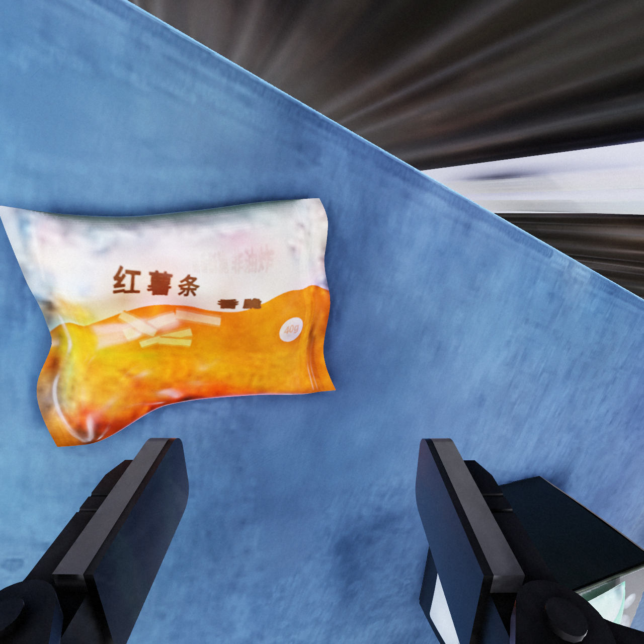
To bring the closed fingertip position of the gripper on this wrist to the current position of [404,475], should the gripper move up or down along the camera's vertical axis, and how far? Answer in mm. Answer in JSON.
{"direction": "down", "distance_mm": 66}

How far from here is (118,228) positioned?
0.441ft

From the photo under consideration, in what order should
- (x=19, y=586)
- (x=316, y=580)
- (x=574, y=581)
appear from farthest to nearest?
(x=316, y=580) > (x=574, y=581) > (x=19, y=586)

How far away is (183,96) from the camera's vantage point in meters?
0.15

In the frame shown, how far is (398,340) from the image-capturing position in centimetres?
21.9

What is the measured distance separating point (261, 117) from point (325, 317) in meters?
0.10

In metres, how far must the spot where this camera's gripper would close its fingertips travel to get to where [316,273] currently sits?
0.10

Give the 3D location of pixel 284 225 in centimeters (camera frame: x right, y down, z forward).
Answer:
(-1.6, -4.2, 16.1)

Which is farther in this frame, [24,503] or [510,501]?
[510,501]

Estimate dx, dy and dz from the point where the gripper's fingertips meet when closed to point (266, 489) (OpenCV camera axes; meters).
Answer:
(-0.027, 0.060, 0.120)

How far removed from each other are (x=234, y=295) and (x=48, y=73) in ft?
0.34

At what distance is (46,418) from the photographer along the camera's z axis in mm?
154

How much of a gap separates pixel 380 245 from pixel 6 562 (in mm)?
241

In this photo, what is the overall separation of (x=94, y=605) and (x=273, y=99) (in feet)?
0.58

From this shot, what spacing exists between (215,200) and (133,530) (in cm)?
13.3

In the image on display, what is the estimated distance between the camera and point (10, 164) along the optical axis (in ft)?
0.45

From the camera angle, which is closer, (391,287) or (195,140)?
(195,140)

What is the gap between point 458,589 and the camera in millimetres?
69

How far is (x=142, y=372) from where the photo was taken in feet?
0.53

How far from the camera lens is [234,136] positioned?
0.524ft

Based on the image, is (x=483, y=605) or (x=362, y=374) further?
(x=362, y=374)

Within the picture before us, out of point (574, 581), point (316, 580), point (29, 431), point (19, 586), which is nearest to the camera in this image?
point (19, 586)

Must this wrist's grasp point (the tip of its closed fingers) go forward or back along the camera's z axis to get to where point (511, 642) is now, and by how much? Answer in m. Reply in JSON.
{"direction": "back", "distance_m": 0.045}

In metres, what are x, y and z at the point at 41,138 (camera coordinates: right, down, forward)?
(-0.106, -0.069, 0.138)

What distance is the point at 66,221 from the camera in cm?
12.9

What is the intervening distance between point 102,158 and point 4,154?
1.25 inches

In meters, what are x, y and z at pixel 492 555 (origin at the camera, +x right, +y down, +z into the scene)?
(0.029, 0.039, 0.062)
